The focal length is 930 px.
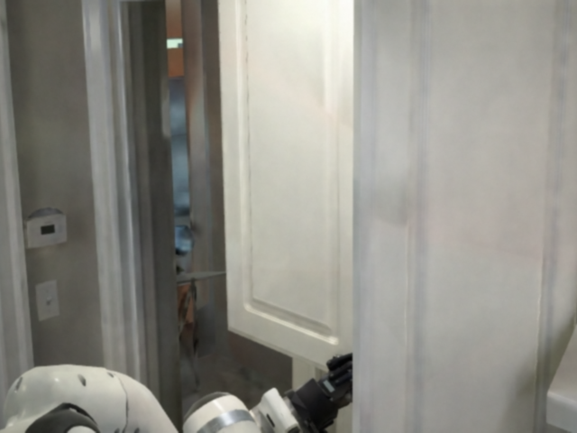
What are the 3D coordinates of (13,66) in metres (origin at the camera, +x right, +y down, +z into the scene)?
(-0.728, -0.398, 2.465)

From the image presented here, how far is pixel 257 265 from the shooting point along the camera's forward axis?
167.4cm

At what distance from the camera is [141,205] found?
2690mm

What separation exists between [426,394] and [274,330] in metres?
0.666

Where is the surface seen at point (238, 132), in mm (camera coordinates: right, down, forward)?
(-89, -150, 1650)

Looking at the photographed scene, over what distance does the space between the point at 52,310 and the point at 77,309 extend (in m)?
0.084

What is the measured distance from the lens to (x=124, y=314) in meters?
2.726

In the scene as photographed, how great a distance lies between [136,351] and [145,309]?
0.126 m

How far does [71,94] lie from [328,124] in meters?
1.316

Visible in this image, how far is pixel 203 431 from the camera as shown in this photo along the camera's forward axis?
1245mm

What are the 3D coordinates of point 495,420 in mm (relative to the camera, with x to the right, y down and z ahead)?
(249, 246, 1112)

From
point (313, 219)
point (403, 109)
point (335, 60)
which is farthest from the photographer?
point (313, 219)

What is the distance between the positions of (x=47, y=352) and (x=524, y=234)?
6.266 ft

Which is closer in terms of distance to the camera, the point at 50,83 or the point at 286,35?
the point at 286,35

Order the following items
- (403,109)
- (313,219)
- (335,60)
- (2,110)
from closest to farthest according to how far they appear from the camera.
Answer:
(403,109) → (335,60) → (313,219) → (2,110)

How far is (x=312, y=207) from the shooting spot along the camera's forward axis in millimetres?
1533

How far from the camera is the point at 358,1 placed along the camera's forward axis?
0.877m

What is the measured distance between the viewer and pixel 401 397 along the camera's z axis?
1000 millimetres

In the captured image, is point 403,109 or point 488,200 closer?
point 403,109

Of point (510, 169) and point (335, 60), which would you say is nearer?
point (510, 169)

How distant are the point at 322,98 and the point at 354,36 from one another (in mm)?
583

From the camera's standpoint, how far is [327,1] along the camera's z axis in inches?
56.23

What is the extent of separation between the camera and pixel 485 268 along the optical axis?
1.049 m
